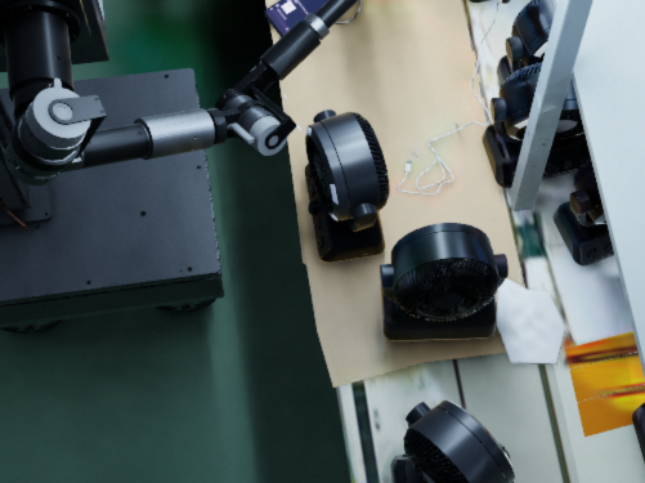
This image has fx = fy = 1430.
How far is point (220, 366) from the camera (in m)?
3.31
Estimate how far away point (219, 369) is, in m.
3.31
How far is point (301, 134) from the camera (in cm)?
270.2
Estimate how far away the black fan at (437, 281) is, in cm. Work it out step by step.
Actual size: about 21.5 cm
Edges: (381, 283), (504, 279)
Apparent size = sqrt((504 - 381)^2 + (283 - 279)^2) = 123 px
Distance from the camera = focal length * actual size / apparent size = 1430 * 21.5 / 123 = 250.0 cm
